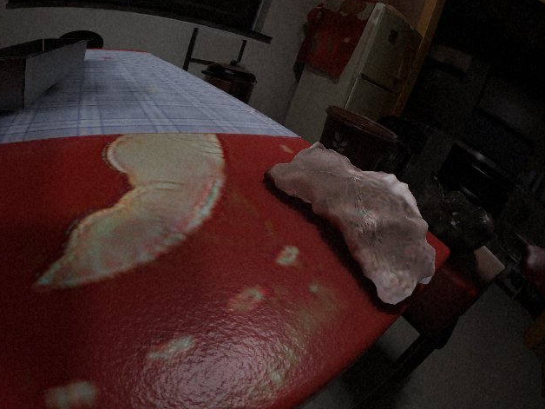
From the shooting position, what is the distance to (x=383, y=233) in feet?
0.326

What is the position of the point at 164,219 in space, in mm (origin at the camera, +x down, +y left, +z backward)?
(6, 41, -95)

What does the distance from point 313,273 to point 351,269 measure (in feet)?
0.063

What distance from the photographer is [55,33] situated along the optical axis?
0.799 m

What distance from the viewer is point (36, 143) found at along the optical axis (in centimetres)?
10.3

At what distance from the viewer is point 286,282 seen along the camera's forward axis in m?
0.088

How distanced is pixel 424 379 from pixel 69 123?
1.311 meters

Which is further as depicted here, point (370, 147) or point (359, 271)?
point (370, 147)

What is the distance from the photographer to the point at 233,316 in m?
0.070

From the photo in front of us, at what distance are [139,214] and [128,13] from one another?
59.23 inches

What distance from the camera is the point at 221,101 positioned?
0.895 ft

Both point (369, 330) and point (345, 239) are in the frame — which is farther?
point (345, 239)

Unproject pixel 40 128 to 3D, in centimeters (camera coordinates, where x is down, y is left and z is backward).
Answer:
(-4.7, 14.4, -11.6)

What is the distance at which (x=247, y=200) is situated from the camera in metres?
0.124

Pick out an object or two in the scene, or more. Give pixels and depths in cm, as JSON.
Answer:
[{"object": "metal utensil tray", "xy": [21, 60], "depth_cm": 10.7}, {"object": "crumpled tissue", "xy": [367, 200], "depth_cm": 11.4}]

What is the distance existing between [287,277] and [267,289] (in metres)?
0.010

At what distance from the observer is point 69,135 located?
0.121 metres
